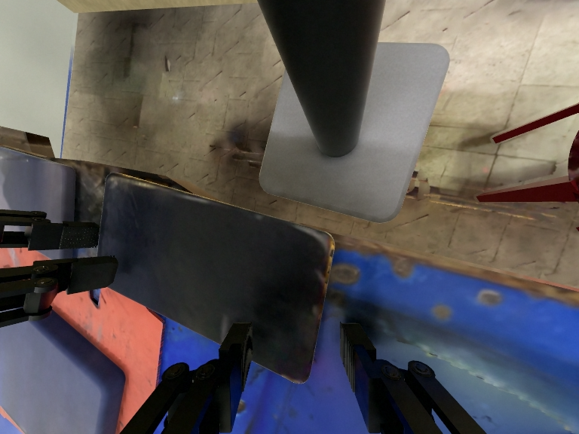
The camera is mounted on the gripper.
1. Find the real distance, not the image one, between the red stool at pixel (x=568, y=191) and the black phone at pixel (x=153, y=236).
approx. 74.3 cm
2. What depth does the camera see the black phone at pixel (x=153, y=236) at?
approx. 11.6 cm
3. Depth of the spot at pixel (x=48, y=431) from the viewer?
approx. 14.5 cm
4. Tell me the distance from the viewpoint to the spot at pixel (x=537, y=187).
approx. 45.2 cm
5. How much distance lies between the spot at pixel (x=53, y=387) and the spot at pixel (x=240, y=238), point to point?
approx. 20.0 cm
